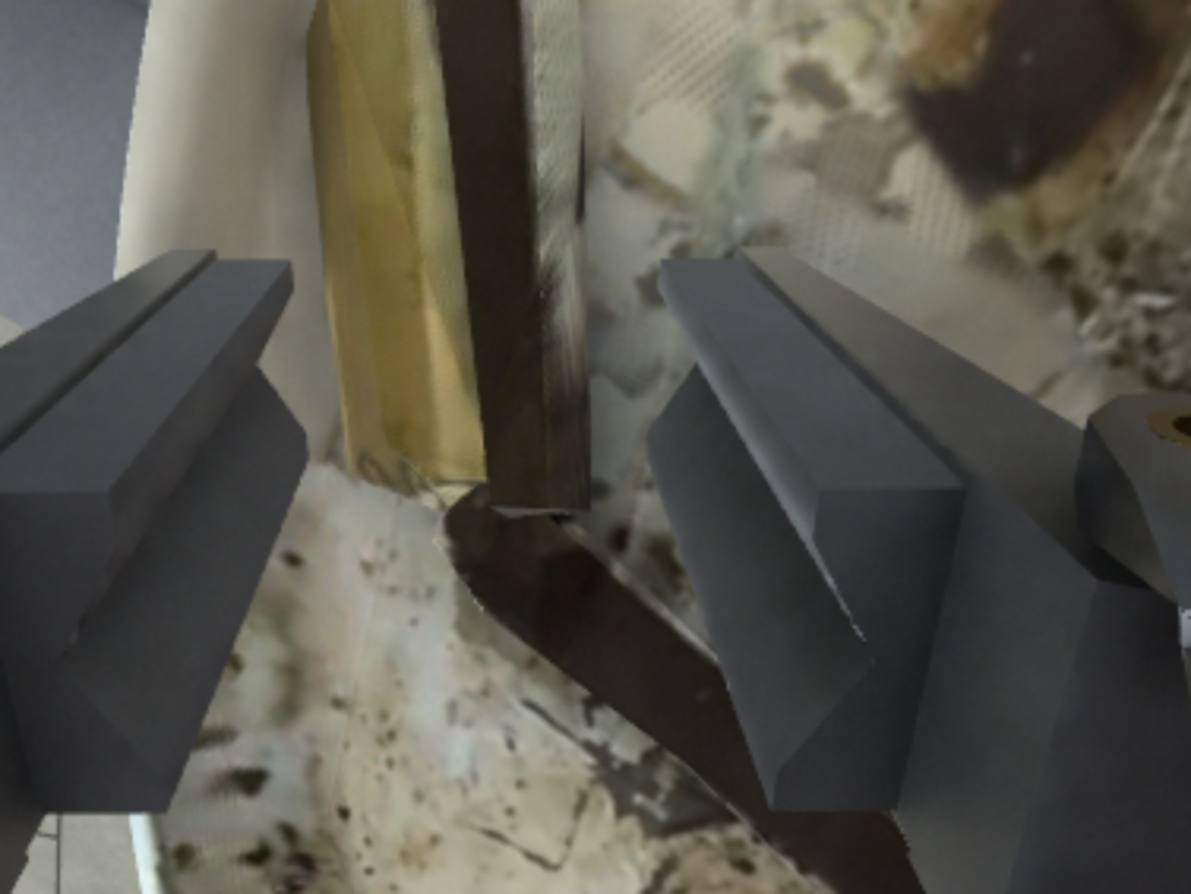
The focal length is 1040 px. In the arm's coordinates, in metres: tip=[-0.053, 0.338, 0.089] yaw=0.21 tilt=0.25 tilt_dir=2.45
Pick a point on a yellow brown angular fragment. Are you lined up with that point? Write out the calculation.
Yellow brown angular fragment: pixel (472, 235)
Spot straight below the gripper: (488, 354)
Error right in the image: about -0.002 m
Error up in the image: about 0.013 m
Image right, in the arm's axes = (cos(yaw), sin(yaw)) = (cos(0.21), sin(0.21)) = (0.978, 0.208)
Image up, in the arm's axes = (-sin(yaw), cos(yaw)) = (-0.208, 0.978)
Move = error right * image right + error up * image up = -0.002 * (0.978, 0.208) + 0.013 * (-0.208, 0.978) = (-0.005, 0.012) m
New position = tip + move = (-0.053, 0.338) + (-0.005, 0.012) = (-0.058, 0.350) m
Length of the move = sqrt((-0.005)^2 + 0.012^2) = 0.013 m
Lined up (within 0.02 m)? 0.013 < 0.02, so yes
